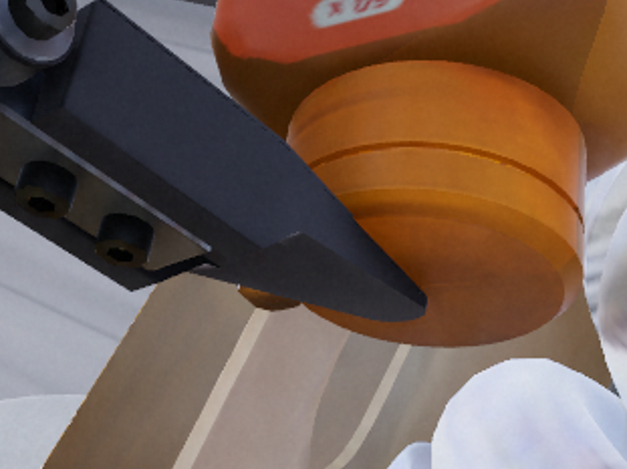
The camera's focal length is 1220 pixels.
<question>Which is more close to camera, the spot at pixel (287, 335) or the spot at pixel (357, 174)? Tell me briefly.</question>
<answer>the spot at pixel (357, 174)</answer>
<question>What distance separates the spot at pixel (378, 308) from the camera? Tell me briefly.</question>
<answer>Maybe 146 millimeters.</answer>
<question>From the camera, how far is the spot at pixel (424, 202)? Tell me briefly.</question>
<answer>Around 130 millimeters.</answer>
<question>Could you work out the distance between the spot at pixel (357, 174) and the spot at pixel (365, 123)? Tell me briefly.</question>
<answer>I'd say 7 millimeters.</answer>
